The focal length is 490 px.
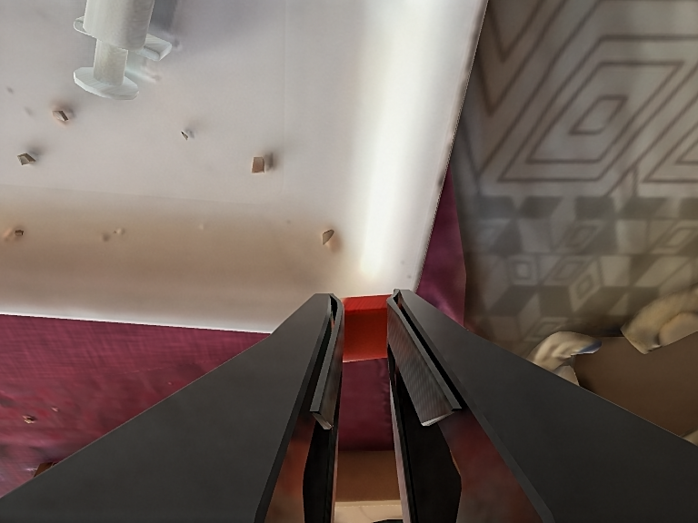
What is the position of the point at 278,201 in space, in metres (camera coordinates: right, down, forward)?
(-0.023, -0.020, 0.163)

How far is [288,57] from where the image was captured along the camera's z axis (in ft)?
0.440

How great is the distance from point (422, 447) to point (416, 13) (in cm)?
9.6

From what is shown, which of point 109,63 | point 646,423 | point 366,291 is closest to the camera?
point 646,423

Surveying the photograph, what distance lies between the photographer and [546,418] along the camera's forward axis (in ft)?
0.157

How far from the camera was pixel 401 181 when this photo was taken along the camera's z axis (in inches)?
5.59

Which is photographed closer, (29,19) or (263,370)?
(263,370)

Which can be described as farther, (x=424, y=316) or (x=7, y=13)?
(x=7, y=13)

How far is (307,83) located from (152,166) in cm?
5.7

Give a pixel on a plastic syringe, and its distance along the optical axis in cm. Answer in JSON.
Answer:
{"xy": [120, 16], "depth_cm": 11.1}

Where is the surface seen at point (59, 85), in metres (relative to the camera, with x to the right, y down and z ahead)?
(-0.082, -0.050, 0.139)

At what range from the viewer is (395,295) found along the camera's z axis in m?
0.100

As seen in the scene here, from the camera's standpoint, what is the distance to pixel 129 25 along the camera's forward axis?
0.113 metres

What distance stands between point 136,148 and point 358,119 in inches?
2.73

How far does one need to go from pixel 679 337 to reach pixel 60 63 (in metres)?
0.240

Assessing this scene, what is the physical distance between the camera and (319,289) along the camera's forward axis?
0.572 feet

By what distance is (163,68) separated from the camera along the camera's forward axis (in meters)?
0.136

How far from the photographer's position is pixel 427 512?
0.083 metres
